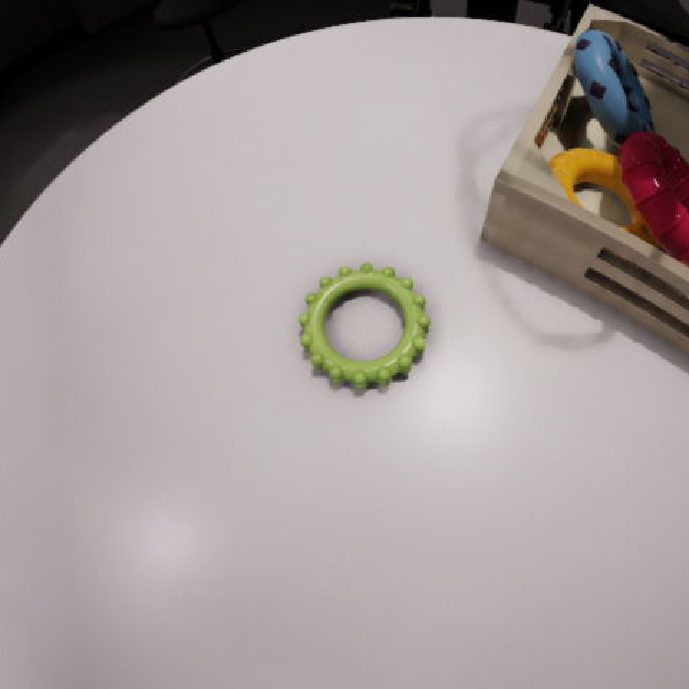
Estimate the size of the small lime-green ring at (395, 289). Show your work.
True size ≈ 6.2 cm
Edge pixels: (304, 333), (428, 317)
Size in pixels = √((428 - 304)² + (333 - 317)²) = 125 px
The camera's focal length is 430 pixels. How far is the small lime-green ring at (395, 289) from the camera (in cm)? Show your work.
Distance from the camera = focal length · true size / size in pixels = 430 · 6.2 / 125 = 21.3 cm
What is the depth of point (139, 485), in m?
0.210
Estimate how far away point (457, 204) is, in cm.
25.2
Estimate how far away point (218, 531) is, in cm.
19.8
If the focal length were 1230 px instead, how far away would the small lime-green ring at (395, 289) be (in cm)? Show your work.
Distance from the camera = focal length · true size / size in pixels = 1230 · 6.2 / 125 = 61.0 cm
